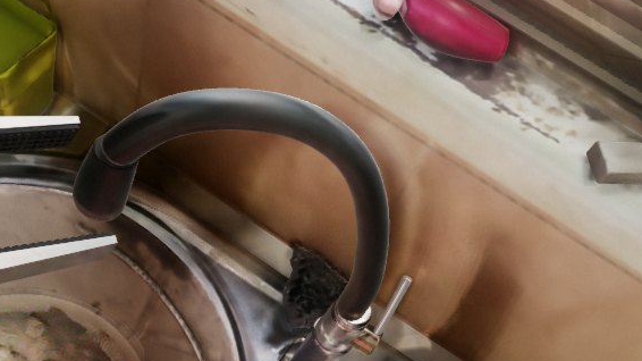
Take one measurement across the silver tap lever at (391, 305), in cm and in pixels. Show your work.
Physical span ≈ 5.0 cm
Endpoints: (376, 334), (408, 276)
Apparent span = √((408 − 376)² + (334 − 276)²) = 66 px
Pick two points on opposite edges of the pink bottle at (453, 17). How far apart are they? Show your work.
Physical span ≈ 3.5 cm
Endpoints: (434, 49), (464, 0)
Apparent span = √((464 − 434)² + (49 − 0)²) = 57 px
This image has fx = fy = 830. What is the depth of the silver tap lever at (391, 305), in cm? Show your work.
Distance from the camera = focal length × physical span ÷ apparent span = 830 × 5.0 ÷ 66 = 62.9 cm
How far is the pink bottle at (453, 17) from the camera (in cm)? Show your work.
Distance from the camera = focal length × physical span ÷ apparent span = 830 × 3.5 ÷ 57 = 51.0 cm
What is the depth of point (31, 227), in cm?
71.3
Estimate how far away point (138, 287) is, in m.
0.729
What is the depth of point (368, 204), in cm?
44.6
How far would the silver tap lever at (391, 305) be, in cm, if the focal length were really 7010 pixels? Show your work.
Distance from the camera = focal length × physical span ÷ apparent span = 7010 × 5.0 ÷ 66 = 531.1 cm
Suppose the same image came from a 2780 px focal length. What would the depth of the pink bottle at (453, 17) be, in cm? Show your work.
Distance from the camera = focal length × physical span ÷ apparent span = 2780 × 3.5 ÷ 57 = 170.7 cm
